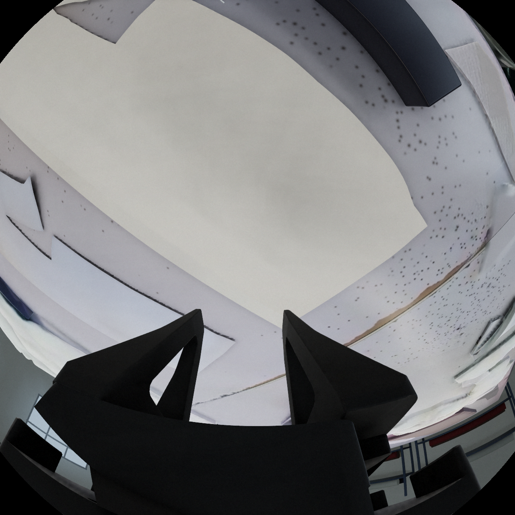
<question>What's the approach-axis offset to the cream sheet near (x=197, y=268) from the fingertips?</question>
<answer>The cream sheet near (x=197, y=268): 70 mm.</answer>
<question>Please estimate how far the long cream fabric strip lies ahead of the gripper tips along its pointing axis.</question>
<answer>Roughly 43 mm.</answer>
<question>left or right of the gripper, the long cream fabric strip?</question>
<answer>Confirmed: left.</answer>
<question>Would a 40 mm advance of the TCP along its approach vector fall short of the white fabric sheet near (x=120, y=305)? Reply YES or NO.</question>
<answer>YES</answer>
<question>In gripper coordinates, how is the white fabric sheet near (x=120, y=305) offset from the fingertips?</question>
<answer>It's 157 mm to the left, 66 mm down and 96 mm forward in the gripper's frame.</answer>
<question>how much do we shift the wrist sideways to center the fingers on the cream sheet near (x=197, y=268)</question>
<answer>From here, 42 mm to the left.</answer>
